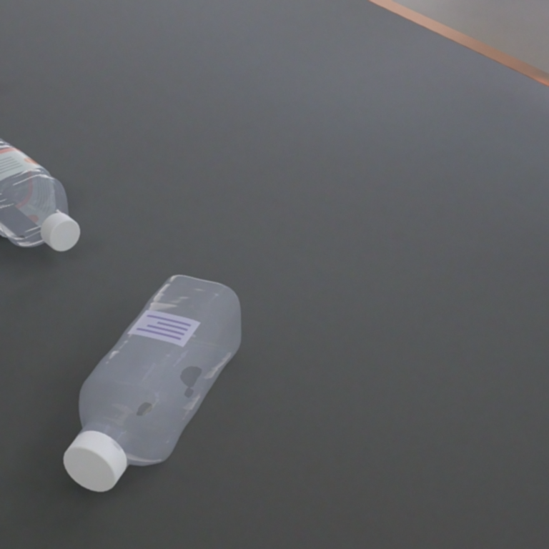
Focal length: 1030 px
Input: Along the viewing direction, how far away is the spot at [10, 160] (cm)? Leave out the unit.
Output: 99.3
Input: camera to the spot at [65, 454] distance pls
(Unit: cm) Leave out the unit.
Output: 69.6
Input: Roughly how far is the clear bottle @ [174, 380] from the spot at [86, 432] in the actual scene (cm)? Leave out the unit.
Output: 7.2
